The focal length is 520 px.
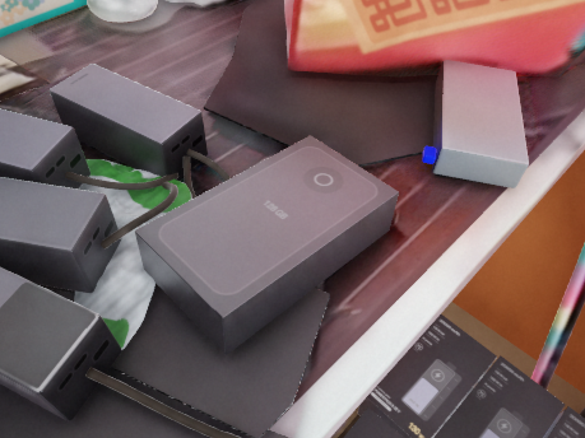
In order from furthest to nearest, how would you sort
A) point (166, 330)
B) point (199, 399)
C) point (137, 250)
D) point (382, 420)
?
point (382, 420) → point (137, 250) → point (166, 330) → point (199, 399)

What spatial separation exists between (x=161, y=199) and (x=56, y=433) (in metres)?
0.180

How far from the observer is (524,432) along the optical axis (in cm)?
67.7

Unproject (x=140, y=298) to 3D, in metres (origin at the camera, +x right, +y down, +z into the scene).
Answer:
(-0.102, 0.054, 0.349)

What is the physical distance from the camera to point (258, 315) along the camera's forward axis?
0.325m

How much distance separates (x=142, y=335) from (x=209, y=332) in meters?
0.050

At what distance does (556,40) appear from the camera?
0.505m

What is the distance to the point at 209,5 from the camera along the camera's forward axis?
0.643 meters

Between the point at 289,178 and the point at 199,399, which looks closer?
the point at 199,399

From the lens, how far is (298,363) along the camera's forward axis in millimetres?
330

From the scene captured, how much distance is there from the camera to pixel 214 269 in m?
0.320

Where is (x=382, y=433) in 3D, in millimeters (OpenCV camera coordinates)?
(118, 281, 673)

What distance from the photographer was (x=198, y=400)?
0.315 metres

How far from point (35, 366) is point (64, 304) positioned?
0.122 ft

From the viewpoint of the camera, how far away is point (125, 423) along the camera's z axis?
308 millimetres

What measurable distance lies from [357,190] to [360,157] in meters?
0.094

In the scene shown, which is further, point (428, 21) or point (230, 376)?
point (428, 21)

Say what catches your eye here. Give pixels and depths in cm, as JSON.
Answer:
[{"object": "rainbow striped pole", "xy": [560, 330], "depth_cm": 86.8}, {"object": "grey rectangular box", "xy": [465, 135], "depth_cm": 43.9}]
